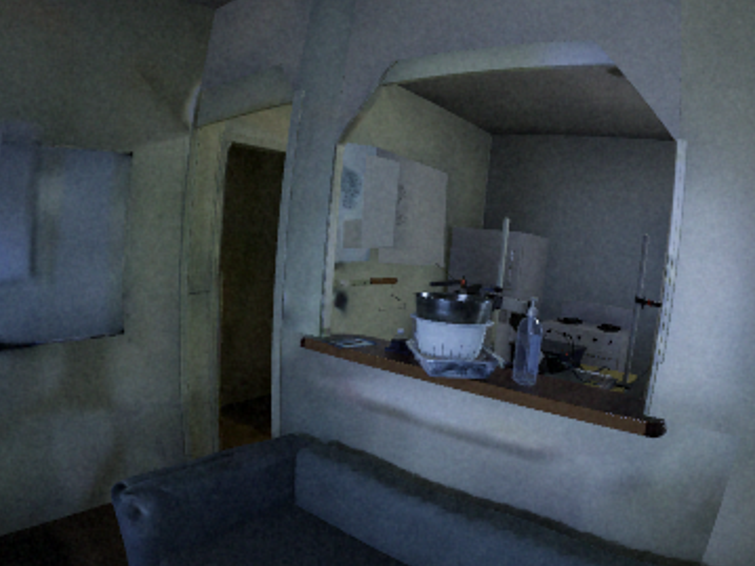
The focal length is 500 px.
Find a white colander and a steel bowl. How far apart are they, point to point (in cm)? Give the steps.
White colander: at (434, 344), depth ≈ 151.6 cm
Steel bowl: at (430, 308), depth ≈ 149.3 cm
Offset in the image plane ≈ 10.8 cm
Depth offset = 151.6 − 149.3 = 2.3 cm
Total distance = √(offset in the image plane² + depth offset²) = √(10.8² + 2.3²) = 11.0 cm
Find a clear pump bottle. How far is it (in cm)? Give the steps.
Position in the image: (533, 337)
Edge pixels: (523, 384), (532, 315)
Size in the image = √((532 − 523)² + (384 − 315)²) = 70 px
Physical size ≈ 20.9 cm
Distance from the camera = focal length × physical size / size in the image = 500 × 20.9 / 70 = 149.3 cm
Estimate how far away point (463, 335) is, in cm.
150.3
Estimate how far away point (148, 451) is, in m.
2.402
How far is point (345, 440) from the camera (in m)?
1.887
